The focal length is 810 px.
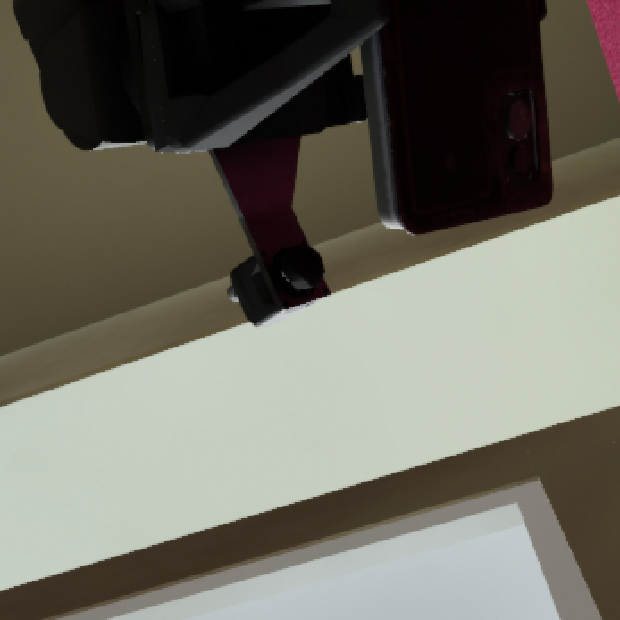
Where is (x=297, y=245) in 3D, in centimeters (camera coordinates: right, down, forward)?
(-0.5, -2.5, 30.3)

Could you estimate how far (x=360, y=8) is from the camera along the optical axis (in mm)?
202

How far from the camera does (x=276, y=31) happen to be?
29.9 cm

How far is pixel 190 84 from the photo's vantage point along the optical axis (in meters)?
0.241

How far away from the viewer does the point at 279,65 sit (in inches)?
8.68

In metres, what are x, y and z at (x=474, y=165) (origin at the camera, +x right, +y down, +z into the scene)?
(0.048, -0.042, 0.234)

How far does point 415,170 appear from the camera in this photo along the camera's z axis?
0.217m

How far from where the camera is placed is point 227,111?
231 mm

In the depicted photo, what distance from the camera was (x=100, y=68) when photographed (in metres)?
0.310

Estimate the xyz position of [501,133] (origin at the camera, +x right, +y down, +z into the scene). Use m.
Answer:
(0.058, -0.054, 0.246)

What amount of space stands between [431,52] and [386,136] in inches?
1.12

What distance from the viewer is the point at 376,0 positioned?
7.83 inches

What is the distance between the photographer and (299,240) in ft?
1.036

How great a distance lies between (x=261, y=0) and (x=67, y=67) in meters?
0.100
